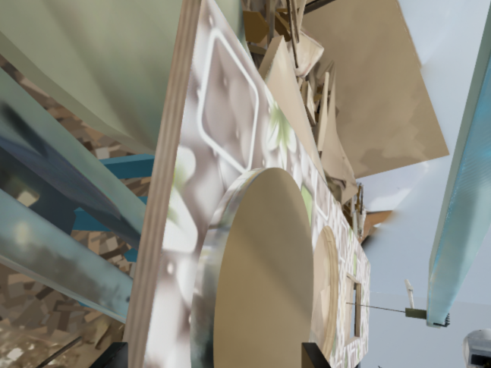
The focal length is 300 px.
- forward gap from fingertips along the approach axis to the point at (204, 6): 5.2 centimeters
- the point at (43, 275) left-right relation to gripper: left
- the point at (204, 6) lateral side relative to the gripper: left
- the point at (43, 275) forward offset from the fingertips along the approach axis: 13.9 centimeters
